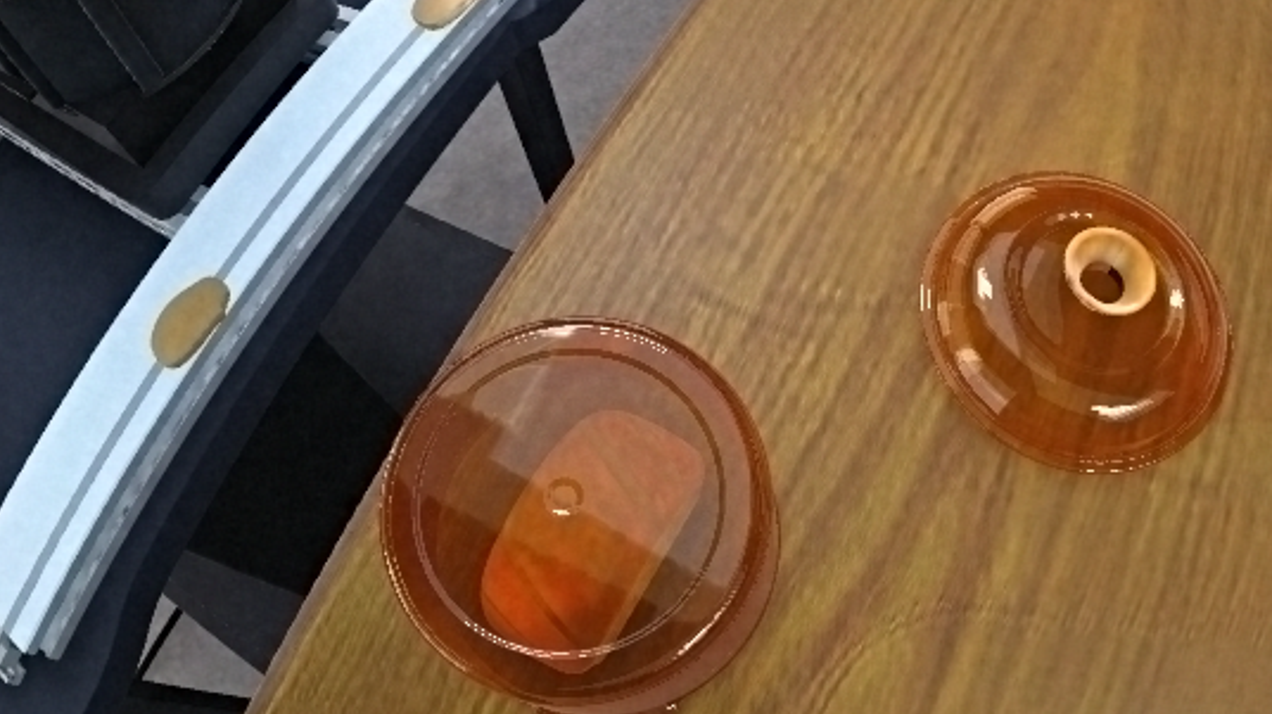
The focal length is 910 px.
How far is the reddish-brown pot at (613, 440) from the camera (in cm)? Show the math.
True span ≈ 8.5 cm
Edge pixels: (432, 384), (739, 654)
Span in the image = √((739 − 432)² + (654 − 384)²) = 409 px
Depth = focal length × true span / span in the image = 910 × 8.5 / 409 = 18.9 cm
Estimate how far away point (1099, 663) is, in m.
0.194
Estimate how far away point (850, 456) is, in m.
0.216
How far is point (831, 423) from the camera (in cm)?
22.0
